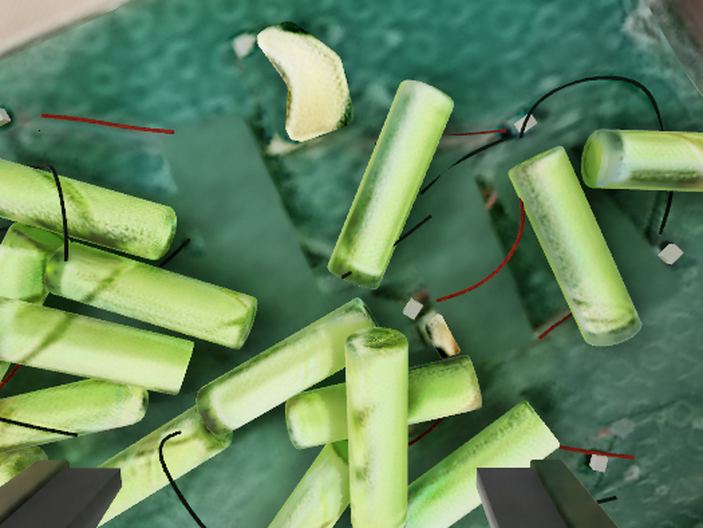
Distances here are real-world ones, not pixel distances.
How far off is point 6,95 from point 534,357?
6.51 inches

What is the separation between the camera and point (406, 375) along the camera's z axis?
10.8cm

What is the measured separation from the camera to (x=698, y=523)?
0.447ft

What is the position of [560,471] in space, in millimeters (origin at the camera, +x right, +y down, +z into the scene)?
(27, 27, 59)

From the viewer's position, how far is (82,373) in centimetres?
12.0

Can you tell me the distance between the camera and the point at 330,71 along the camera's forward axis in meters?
0.12

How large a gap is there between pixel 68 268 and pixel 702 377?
0.18m

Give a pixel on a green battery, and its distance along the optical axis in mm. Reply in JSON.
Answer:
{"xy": [376, 430], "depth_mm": 107}

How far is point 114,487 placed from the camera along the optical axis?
6.2 centimetres

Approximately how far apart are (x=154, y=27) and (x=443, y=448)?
0.14 meters

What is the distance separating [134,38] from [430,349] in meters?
0.12

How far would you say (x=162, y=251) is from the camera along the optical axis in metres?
0.13

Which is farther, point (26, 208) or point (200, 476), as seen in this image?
point (200, 476)

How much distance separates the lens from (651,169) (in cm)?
11.0

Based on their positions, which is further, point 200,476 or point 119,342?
point 200,476

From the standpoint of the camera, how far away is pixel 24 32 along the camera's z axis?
0.433ft

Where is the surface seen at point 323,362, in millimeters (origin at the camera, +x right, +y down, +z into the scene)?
(-7, 25, 121)
